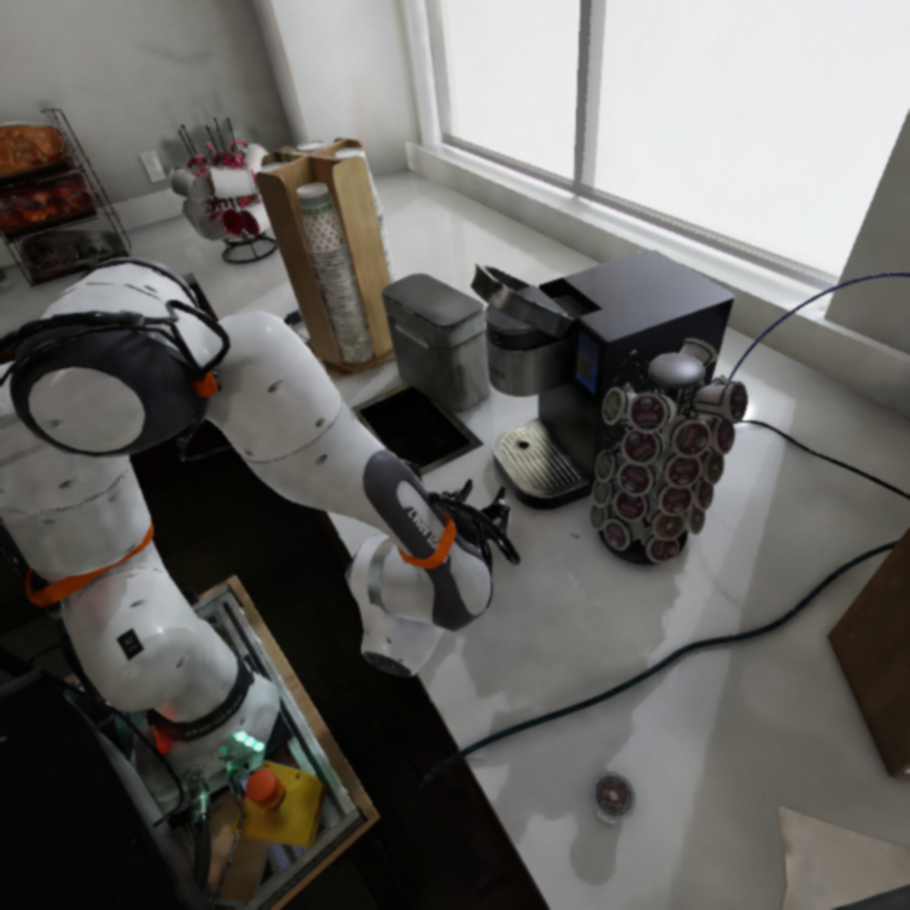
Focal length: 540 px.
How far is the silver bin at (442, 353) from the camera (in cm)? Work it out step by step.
True size ≈ 30.8 cm
Edge pixels: (426, 274), (456, 412)
Apparent size = sqrt((456 - 426)^2 + (412 - 274)^2) = 141 px
Depth = focal length * true size / apparent size = 540 * 30.8 / 141 = 118.0 cm
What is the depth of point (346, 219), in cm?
110.1
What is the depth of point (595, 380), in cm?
82.9
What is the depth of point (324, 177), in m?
1.11
